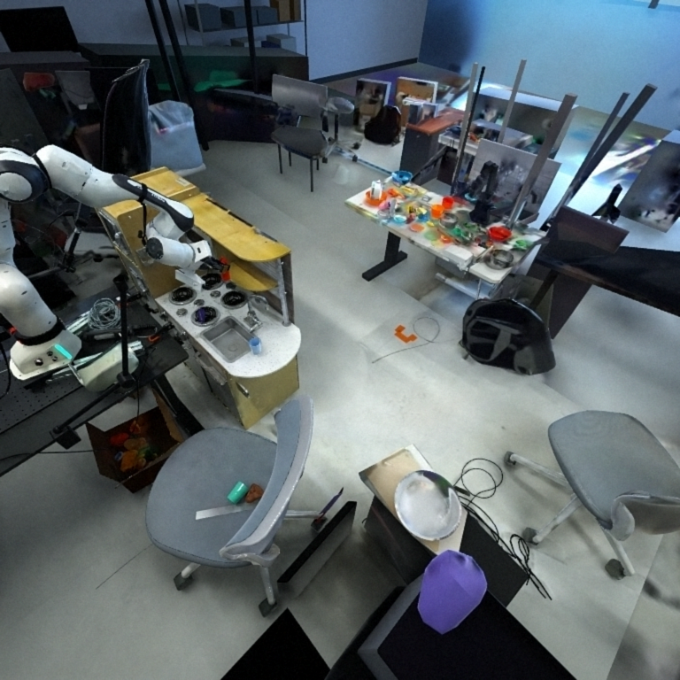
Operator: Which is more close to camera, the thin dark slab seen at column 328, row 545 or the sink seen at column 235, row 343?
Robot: The thin dark slab.
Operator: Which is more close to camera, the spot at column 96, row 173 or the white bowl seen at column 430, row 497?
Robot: The spot at column 96, row 173.
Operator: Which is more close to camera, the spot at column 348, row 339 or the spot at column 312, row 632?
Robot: The spot at column 312, row 632.
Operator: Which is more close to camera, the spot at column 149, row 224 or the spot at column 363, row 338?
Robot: The spot at column 149, row 224.
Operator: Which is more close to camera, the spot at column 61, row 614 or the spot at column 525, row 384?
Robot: The spot at column 61, row 614.
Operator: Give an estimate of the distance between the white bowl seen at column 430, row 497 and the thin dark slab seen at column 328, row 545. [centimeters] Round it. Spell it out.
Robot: Forty-eight centimetres.
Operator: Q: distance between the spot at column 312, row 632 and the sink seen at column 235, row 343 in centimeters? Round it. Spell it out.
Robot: One hundred twenty-five centimetres.
